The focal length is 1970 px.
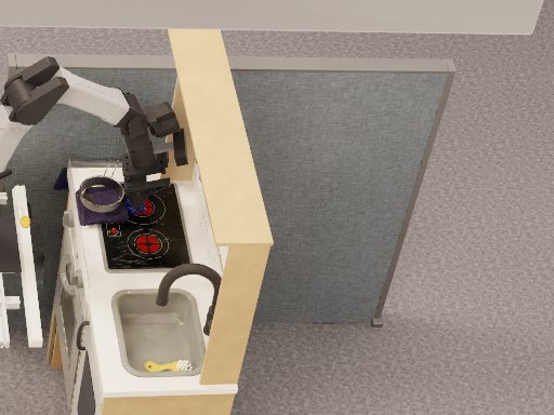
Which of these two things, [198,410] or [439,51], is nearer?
[198,410]

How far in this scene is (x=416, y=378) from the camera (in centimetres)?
505.2

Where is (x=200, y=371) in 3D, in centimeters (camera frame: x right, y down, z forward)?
(-15.8, 34.0, 408.5)

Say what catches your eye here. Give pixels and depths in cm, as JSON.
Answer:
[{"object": "toy oven door", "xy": [68, 346], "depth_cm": 451.8}, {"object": "pan", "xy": [96, 183], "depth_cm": 440.4}]

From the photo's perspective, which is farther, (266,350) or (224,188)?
(266,350)

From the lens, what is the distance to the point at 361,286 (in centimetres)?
505.8

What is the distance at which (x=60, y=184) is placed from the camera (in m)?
4.59

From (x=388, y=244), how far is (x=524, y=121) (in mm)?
1071

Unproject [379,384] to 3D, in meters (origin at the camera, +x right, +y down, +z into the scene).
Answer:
(0.260, 0.450, 5.017)

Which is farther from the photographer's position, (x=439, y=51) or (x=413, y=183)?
(x=439, y=51)

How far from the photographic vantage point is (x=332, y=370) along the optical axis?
5.02 m

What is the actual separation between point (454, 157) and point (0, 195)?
5.685ft

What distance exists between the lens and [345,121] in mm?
4626

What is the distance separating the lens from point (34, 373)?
4847 mm

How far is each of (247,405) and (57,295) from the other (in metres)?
0.57

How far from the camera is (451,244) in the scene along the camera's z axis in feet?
17.82

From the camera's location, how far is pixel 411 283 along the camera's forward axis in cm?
529.6

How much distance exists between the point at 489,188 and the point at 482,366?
0.69m
